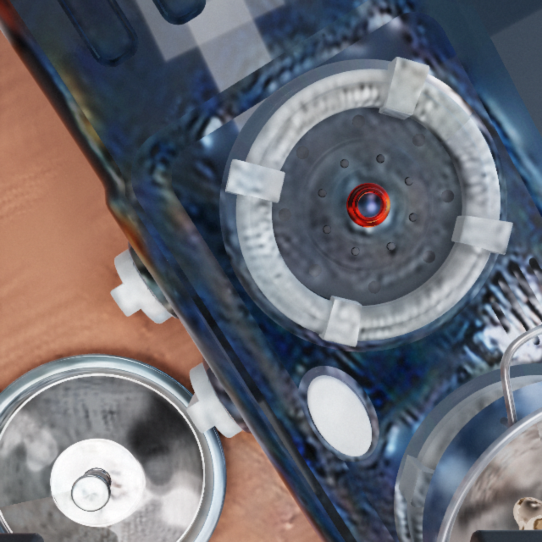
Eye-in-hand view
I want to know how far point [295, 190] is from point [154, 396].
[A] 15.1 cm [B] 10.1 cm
B
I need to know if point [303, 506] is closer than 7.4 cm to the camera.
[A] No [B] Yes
A
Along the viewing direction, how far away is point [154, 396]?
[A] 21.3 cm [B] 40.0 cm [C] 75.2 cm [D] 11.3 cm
A
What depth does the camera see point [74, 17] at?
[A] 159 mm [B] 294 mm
A
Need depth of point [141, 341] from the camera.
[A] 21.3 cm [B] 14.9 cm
A
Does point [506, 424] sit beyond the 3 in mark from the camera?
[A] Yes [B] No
A
